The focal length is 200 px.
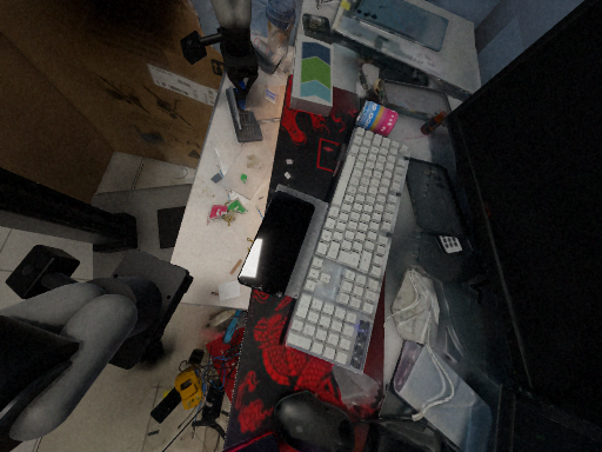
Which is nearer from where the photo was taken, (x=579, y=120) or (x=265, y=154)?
(x=579, y=120)

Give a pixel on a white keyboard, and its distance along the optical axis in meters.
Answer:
(380, 164), 0.404 meters

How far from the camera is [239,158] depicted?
520mm

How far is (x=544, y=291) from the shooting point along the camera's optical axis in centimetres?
27.3

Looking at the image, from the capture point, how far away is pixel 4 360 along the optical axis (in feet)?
0.320

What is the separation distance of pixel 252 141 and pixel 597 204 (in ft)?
1.943

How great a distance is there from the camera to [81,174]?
1.041 meters

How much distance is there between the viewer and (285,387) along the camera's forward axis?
296 mm

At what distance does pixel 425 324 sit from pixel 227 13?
65.0 cm

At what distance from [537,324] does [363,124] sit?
42.3cm

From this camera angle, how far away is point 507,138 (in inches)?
12.05

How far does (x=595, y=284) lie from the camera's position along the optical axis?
23.2 centimetres

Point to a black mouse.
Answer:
(323, 429)

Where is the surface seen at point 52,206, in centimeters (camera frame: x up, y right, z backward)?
(5.5, -70.7, -57.6)

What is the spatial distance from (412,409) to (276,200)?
39.9 centimetres

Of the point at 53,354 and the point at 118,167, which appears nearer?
the point at 53,354

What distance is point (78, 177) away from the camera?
102.5 centimetres

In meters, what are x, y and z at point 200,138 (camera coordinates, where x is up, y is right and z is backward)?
(0.443, -0.508, -1.024)

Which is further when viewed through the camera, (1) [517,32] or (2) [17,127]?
(2) [17,127]
